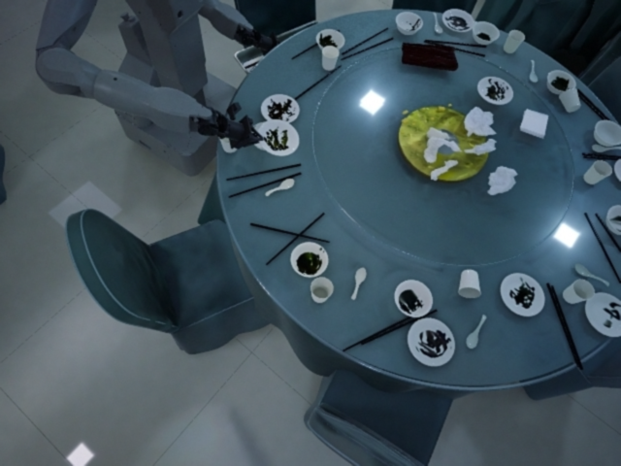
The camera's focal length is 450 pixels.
Q1. How far away from the viewer does the white plate at pixel <277, 133> sit? Use meters.
A1. 1.54 m

Q2. How far off is the white cup at pixel <585, 290> from whoever took this picture? Use meters.
A2. 1.42 m

Q3. What distance separates the chair at pixel <372, 421> from the camera? Use meters.
A3. 1.53 m

Q4. Is the white bowl at pixel <405, 25> less than 3 m out from the lens? Yes or no?
A4. Yes

Q5. If I drew a straight line from the chair at pixel <372, 421> to the white plate at pixel <277, 133>, how long would it be? Use meters.
A5. 1.04 m

Q6. Depth check: which is nearer the camera, the spot at <131, 92> or the glass turntable at pixel <362, 182>?
A6. The spot at <131, 92>

Q7. Judging from the image, how far is the glass turntable at pixel <362, 182> from the white bowl at pixel <405, 25>? Use meters.
A7. 0.85 m

Q8. Camera-to-spot at <452, 131> range? Use meters.
A8. 1.68 m

